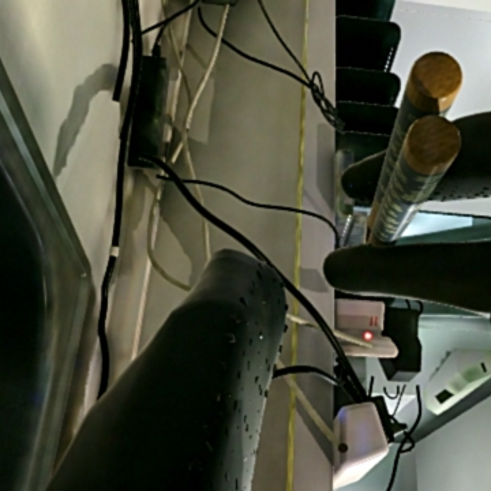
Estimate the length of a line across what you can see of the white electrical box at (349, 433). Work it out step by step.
True span ≈ 5.7 cm
Edges: (335, 418), (376, 462)
Span in the image = √((376 − 335)² + (462 − 418)²) = 60 px
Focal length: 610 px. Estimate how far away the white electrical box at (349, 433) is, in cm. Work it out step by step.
Depth = focal length × true span ÷ span in the image = 610 × 5.7 ÷ 60 = 58.0 cm
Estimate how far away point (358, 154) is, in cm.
83.8
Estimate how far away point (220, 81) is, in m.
0.856
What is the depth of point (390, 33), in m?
0.939
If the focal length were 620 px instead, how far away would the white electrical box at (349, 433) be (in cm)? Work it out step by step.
Depth = focal length × true span ÷ span in the image = 620 × 5.7 ÷ 60 = 58.9 cm
